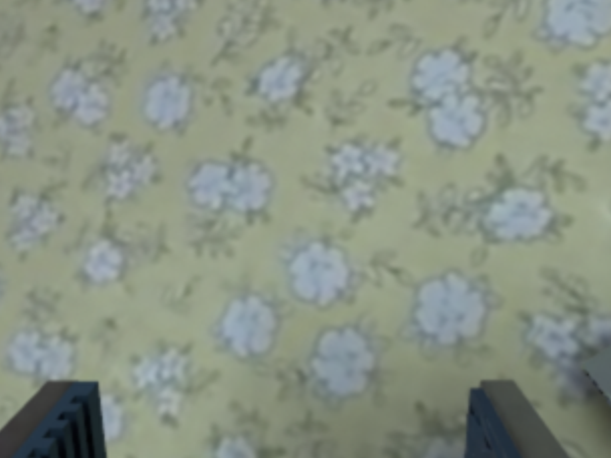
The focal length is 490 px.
1. For this image, determine the depth of the surface at <503, 109>.
17.2 cm
2. What depth does the camera see the surface at <83, 55> at?
23.7 cm
3. What's the camera's distance to the surface at <262, 284>?
19.8 cm
4. Tell me how far it is between the surface at <503, 109> and the surface at <83, 55>.
19.4 cm
5. What distance is there between the surface at <195, 213> and the surface at <49, 262>?
7.9 cm
6. In the actual world, the surface at <350, 312> is how far from the surface at <262, 284>?
3.7 cm
7. Report the depth value at the surface at <195, 213>.
21.0 cm
8. Along the camera's optical axis, how much farther is the surface at <49, 262> than the surface at <350, 312>?
4.8 cm
